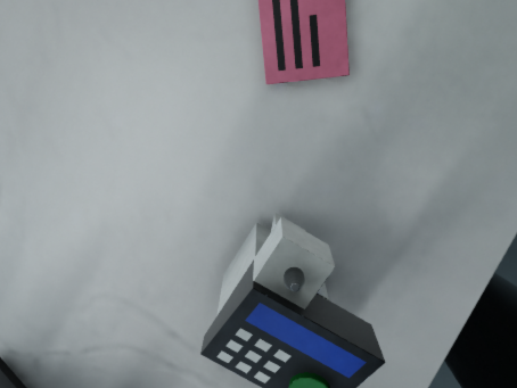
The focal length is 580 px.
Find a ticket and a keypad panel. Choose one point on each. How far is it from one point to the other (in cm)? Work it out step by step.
Ticket: pixel (316, 23), depth ≈ 22.9 cm
Keypad panel: pixel (321, 352), depth ≈ 20.1 cm
Offset across the image ≈ 12.4 cm
Depth offset = 22.9 − 20.1 = 2.8 cm
Total distance = √(offset across the image² + depth offset²) = √(12.4² + 2.8²) = 12.7 cm
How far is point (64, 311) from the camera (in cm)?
27.7
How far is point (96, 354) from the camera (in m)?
0.28
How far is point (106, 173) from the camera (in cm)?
25.6
